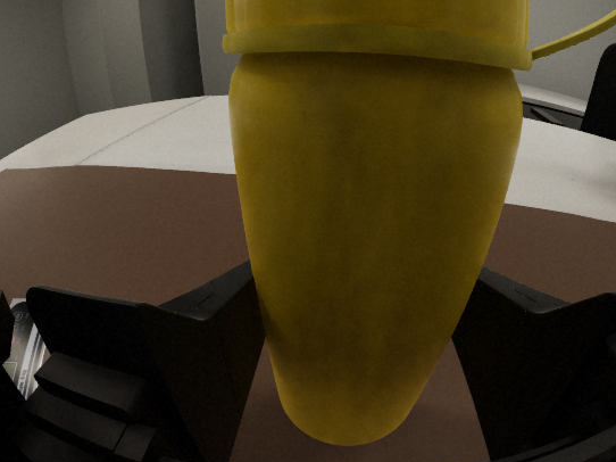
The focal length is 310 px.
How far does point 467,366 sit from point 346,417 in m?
0.041

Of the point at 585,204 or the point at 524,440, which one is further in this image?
the point at 585,204

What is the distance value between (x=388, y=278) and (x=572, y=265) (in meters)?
0.344

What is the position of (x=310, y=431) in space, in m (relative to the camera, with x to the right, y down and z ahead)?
(0.001, 0.081, 0.110)

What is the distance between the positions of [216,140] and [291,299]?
603mm

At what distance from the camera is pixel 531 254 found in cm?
27.9

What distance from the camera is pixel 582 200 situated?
373 millimetres

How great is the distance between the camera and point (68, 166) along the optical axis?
55.7 centimetres

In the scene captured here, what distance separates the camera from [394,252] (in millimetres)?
49

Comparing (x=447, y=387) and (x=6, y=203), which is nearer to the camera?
(x=447, y=387)

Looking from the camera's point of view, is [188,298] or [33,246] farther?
[33,246]

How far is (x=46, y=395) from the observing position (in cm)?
3.9

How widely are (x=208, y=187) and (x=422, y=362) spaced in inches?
15.74

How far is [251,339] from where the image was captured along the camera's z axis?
81 mm

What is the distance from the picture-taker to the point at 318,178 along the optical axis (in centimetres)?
4.5

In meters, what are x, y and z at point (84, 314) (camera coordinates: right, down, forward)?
(-0.034, 0.013, 0.038)

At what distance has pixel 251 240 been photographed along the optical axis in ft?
0.223
